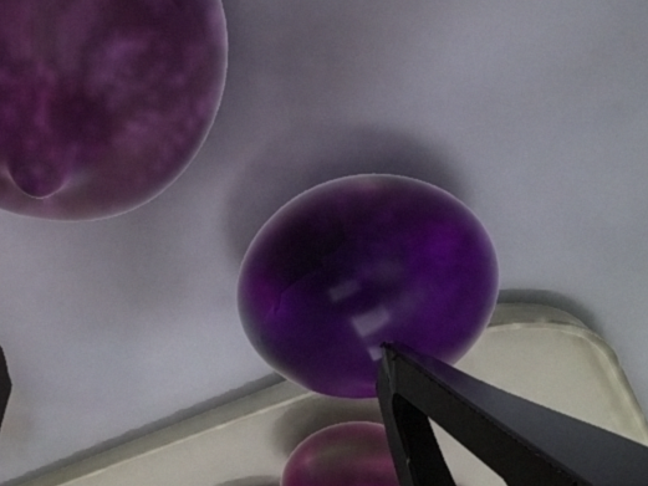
(1) Could you figure out which of the spot at pixel [86, 157] and the purple onion located at [353, 239] is farther away?
a. the spot at pixel [86, 157]
b. the purple onion located at [353, 239]
Solution: b
(2) I need to know which of the spot at pixel [325, 272] and the spot at pixel [122, 132] is farther from the camera.
a. the spot at pixel [122, 132]
b. the spot at pixel [325, 272]
Solution: b
(3) So how far is the purple onion located at [353, 239] from the spot at pixel [503, 369]?
a. 0.142 meters
b. 0.299 meters
Solution: a
(4) Is the spot at pixel [154, 122] less than 0.21 meters from the camera?
a. Yes
b. No
Solution: a
(5) What distance separates the spot at pixel [36, 78] from the camera?
a. 0.036 meters
b. 0.102 meters
c. 0.022 meters
d. 0.061 meters
Solution: b
